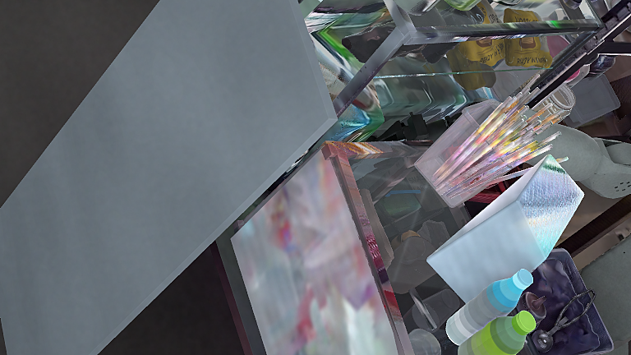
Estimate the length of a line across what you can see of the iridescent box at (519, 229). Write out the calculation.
Actual size ≈ 26.3 cm
Opposite edges: (451, 288), (575, 182)
Size in pixels = √((575 - 451)² + (288 - 182)²) = 163 px
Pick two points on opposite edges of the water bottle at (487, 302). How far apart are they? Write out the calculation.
Actual size ≈ 4.5 cm
Opposite edges: (480, 292), (497, 317)
Size in pixels = √((497 - 480)² + (317 - 292)²) = 30 px
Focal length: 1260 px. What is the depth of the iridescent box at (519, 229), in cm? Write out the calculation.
Depth = focal length · actual size / size in pixels = 1260 · 26.3 / 163 = 203.3 cm
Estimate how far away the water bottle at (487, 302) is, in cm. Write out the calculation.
Depth = focal length · actual size / size in pixels = 1260 · 4.5 / 30 = 189.0 cm
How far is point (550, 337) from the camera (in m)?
2.534
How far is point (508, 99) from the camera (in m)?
1.984
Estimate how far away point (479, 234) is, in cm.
199.7
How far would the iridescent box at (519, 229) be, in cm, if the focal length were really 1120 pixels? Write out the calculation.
Depth = focal length · actual size / size in pixels = 1120 · 26.3 / 163 = 180.7 cm
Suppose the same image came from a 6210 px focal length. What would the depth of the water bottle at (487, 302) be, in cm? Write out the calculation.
Depth = focal length · actual size / size in pixels = 6210 · 4.5 / 30 = 931.5 cm
